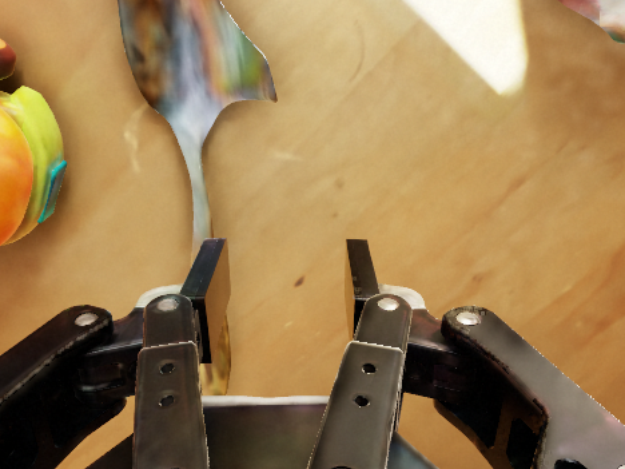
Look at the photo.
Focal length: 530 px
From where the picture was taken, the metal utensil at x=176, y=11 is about two hundred two millimetres away.
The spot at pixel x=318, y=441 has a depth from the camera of eighty-eight millimetres.
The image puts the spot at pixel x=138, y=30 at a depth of two hundred one millimetres.
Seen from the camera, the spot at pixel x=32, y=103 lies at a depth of two hundred eight millimetres.
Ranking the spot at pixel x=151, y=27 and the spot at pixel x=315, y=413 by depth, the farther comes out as the spot at pixel x=151, y=27.
